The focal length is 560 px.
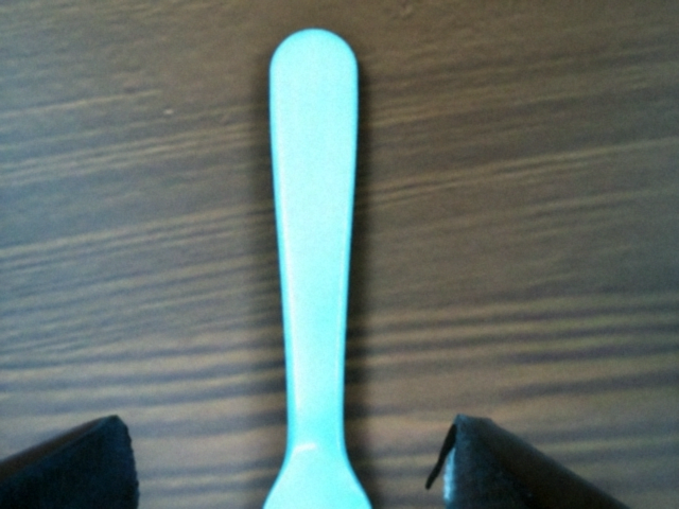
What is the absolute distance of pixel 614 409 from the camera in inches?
5.10

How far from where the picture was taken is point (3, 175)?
5.49 inches

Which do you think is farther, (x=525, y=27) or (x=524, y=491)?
(x=525, y=27)

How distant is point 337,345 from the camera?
122mm

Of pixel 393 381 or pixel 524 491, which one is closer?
pixel 524 491

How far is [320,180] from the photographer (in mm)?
130

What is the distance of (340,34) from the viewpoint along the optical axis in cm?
14.8

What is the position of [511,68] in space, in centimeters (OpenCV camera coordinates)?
(4.5, -4.9, 14.7)

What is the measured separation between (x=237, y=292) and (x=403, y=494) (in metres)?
0.060

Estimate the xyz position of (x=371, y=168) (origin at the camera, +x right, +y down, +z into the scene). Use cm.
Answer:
(0.8, -2.2, 14.1)

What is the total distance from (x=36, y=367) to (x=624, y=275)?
0.142m

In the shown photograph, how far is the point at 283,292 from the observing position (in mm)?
125

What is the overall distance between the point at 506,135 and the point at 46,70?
0.395ft

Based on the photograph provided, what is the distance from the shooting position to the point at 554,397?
13.0 cm

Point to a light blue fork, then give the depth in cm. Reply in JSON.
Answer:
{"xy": [329, 63], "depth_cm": 13.8}

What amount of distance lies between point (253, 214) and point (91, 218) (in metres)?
0.040

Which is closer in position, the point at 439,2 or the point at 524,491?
the point at 524,491

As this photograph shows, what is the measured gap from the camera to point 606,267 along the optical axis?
0.136m
